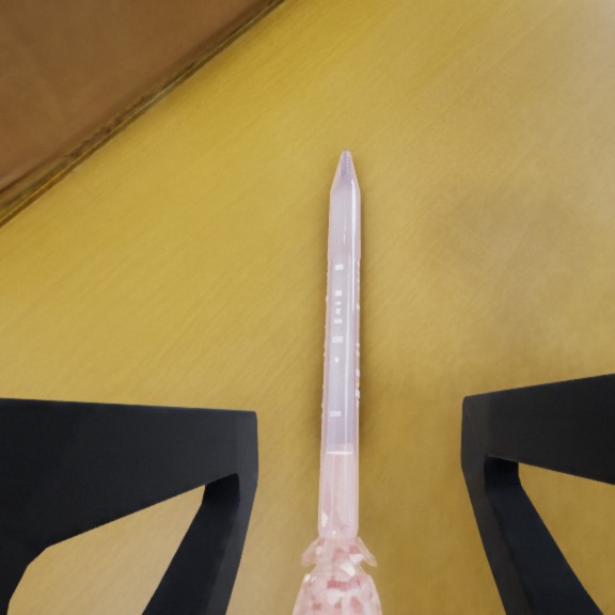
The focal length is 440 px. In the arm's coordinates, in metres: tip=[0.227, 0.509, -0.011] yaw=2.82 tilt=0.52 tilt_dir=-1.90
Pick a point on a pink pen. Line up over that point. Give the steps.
Pink pen: pixel (327, 583)
Spot straight below the gripper: (356, 451)
Offset right in the image ≈ -0.007 m
Offset up in the image ≈ -0.030 m
Image right, in the arm's axes = (cos(yaw), sin(yaw)) = (cos(2.82), sin(2.82)) = (-0.949, 0.316)
Image up, in the arm's axes = (-sin(yaw), cos(yaw)) = (-0.316, -0.949)
Move = offset right × image right + offset up × image up = -0.007 × (-0.949, 0.316) + (-0.030) × (-0.316, -0.949) = (0.016, 0.026) m
Target = tip + move = (0.227, 0.509) + (0.016, 0.026) = (0.243, 0.535) m
Length of the move = √(0.016² + 0.026²) = 0.031 m
Already lined up (within 0.02 m)? 0.031 ≥ 0.02, so no
